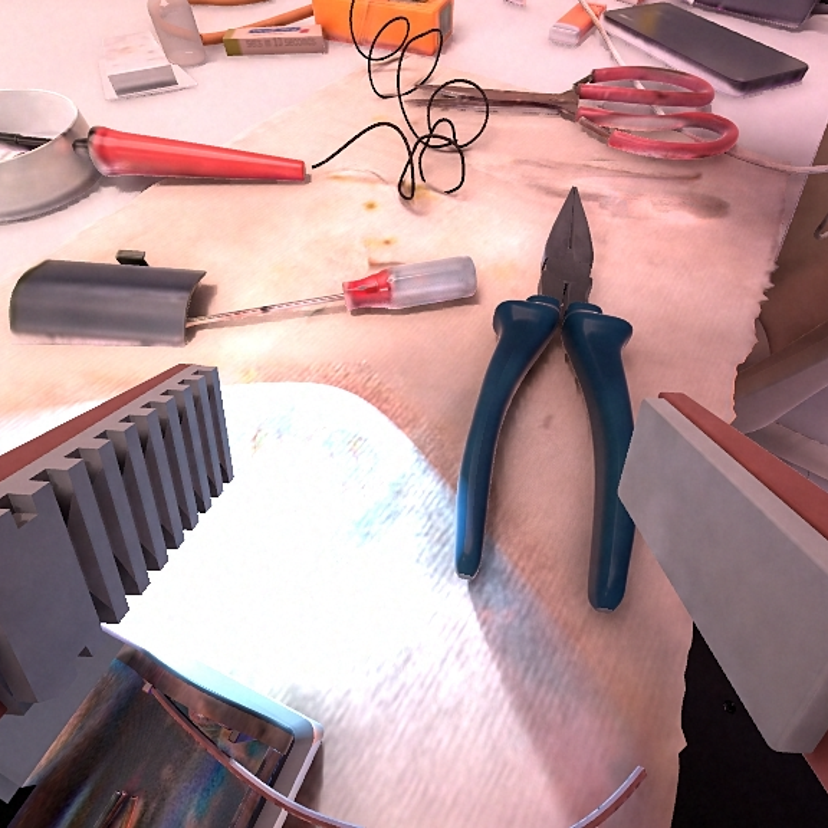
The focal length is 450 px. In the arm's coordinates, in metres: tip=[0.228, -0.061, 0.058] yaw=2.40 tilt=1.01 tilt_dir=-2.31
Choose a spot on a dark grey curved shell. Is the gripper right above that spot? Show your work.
Dark grey curved shell: at (151, 301)
Going straight down, the gripper lands at: (422, 562)
Offset right in the picture ≈ -0.116 m
Offset up in the picture ≈ 0.092 m
Picture right, in the arm's axes = (cos(yaw), sin(yaw)) = (cos(2.40), sin(2.40)) = (-0.737, 0.675)
Picture up, in the arm's axes = (-sin(yaw), cos(yaw)) = (-0.675, -0.737)
Move = offset right · picture right + offset up · picture up = -0.116 · (-0.737, 0.675) + 0.092 · (-0.675, -0.737) = (0.023, -0.146) m
Goal = tip + move = (0.228, -0.061) + (0.023, -0.146) = (0.251, -0.207) m
Length of the move = √(0.023² + (-0.146)²) = 0.148 m
Lined up (within 0.02 m)? 0.148 ≥ 0.02, so no
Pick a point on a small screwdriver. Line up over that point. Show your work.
Small screwdriver: at (408, 293)
Going straight down, the gripper lands at: (422, 562)
Offset right in the picture ≈ -0.013 m
Offset up in the picture ≈ 0.105 m
Picture right, in the arm's axes = (cos(yaw), sin(yaw)) = (cos(2.40), sin(2.40)) = (-0.737, 0.675)
Picture up, in the arm's axes = (-sin(yaw), cos(yaw)) = (-0.675, -0.737)
Move = offset right · picture right + offset up · picture up = -0.013 · (-0.737, 0.675) + 0.105 · (-0.675, -0.737) = (-0.061, -0.086) m
Goal = tip + move = (0.228, -0.061) + (-0.061, -0.086) = (0.167, -0.147) m
Length of the move = √((-0.061)² + (-0.086)²) = 0.105 m
Already lined up (within 0.02 m)? 0.105 ≥ 0.02, so no
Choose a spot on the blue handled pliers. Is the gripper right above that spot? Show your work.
Blue handled pliers: at (584, 337)
Going straight down, the gripper lands at: (422, 562)
Offset right in the picture ≈ 0.053 m
Offset up in the picture ≈ 0.080 m
Picture right, in the arm's axes = (cos(yaw), sin(yaw)) = (cos(2.40), sin(2.40)) = (-0.737, 0.675)
Picture up, in the arm's axes = (-sin(yaw), cos(yaw)) = (-0.675, -0.737)
Move = offset right · picture right + offset up · picture up = 0.053 · (-0.737, 0.675) + 0.080 · (-0.675, -0.737) = (-0.093, -0.023) m
Goal = tip + move = (0.228, -0.061) + (-0.093, -0.023) = (0.135, -0.084) m
Length of the move = √((-0.093)² + (-0.023)²) = 0.096 m
Lined up (within 0.02 m)? 0.096 ≥ 0.02, so no
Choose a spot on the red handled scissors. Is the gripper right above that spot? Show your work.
Red handled scissors: at (584, 118)
Going straight down, the gripper lands at: (422, 562)
Offset right in the picture ≈ 0.082 m
Offset up in the picture ≈ 0.279 m
Picture right, in the arm's axes = (cos(yaw), sin(yaw)) = (cos(2.40), sin(2.40)) = (-0.737, 0.675)
Picture up, in the arm's axes = (-sin(yaw), cos(yaw)) = (-0.675, -0.737)
Move = offset right · picture right + offset up · picture up = 0.082 · (-0.737, 0.675) + 0.279 · (-0.675, -0.737) = (-0.249, -0.150) m
Goal = tip + move = (0.228, -0.061) + (-0.249, -0.150) = (-0.021, -0.211) m
Length of the move = √((-0.249)² + (-0.150)²) = 0.291 m
Lined up (within 0.02 m)? 0.291 ≥ 0.02, so no
